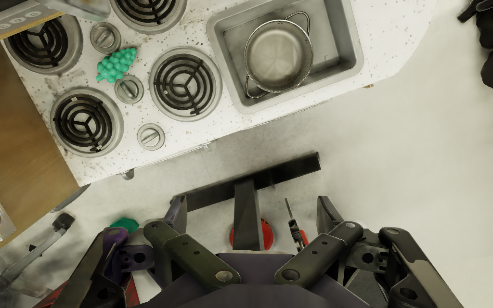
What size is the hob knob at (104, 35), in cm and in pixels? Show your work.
Real span ≈ 3.6 cm
Endpoints: (99, 46), (108, 28)
Span in the image = √((108 - 99)² + (46 - 28)²) = 20 px
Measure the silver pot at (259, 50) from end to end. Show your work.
Real span ≈ 13.0 cm
Endpoints: (273, 19), (281, 92)
Span in the image = √((281 - 273)² + (92 - 19)²) = 73 px
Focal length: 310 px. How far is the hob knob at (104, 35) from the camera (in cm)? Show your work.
Depth = focal length × real span / span in the image = 310 × 3.6 / 20 = 55.8 cm
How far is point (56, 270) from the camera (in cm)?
134.0
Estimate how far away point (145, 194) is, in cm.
124.7
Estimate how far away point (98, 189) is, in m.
1.24
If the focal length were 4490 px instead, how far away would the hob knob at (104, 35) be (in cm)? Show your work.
Depth = focal length × real span / span in the image = 4490 × 3.6 / 20 = 808.2 cm
